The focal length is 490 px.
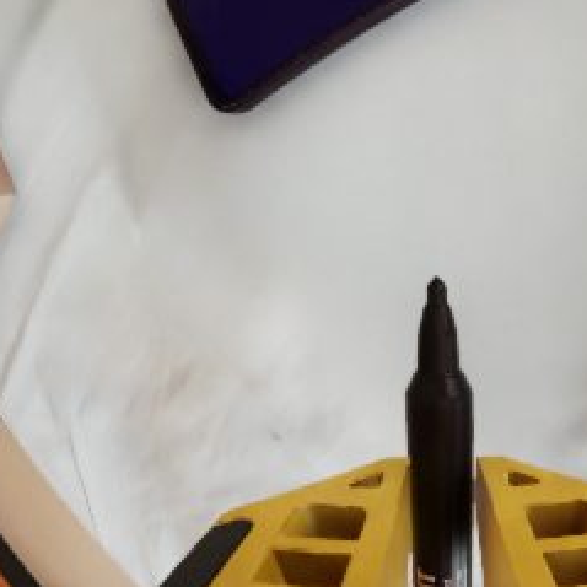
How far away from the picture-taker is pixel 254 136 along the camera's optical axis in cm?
16.3

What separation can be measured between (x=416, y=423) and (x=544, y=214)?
3.21 inches

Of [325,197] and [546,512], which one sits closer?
[546,512]

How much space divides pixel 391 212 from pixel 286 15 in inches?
2.84

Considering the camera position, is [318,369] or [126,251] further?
[126,251]

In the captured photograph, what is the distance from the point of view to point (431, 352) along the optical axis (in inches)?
3.17

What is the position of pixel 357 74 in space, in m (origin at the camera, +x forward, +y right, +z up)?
(0.144, 0.017, 0.068)

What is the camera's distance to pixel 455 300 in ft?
0.47

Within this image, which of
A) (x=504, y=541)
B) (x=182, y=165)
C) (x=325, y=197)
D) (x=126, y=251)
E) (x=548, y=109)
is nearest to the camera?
(x=504, y=541)

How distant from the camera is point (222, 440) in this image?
19.5cm

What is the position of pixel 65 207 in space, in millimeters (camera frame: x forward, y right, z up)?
(215, -109, 39)

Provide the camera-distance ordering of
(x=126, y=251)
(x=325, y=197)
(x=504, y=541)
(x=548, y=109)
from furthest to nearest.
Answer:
1. (x=126, y=251)
2. (x=325, y=197)
3. (x=548, y=109)
4. (x=504, y=541)

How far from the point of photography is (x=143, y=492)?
23.0 cm

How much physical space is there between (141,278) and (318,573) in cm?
16.0

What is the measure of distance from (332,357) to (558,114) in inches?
4.15

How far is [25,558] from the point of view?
1429 mm

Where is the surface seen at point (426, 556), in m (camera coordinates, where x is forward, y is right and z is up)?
(0.082, 0.023, -0.050)

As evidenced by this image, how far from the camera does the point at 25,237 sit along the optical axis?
231mm

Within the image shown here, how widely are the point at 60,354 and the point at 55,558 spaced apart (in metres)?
1.48

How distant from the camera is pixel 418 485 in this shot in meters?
0.08

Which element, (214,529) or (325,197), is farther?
(325,197)

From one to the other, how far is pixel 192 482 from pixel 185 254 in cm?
9.8

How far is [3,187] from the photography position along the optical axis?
221mm
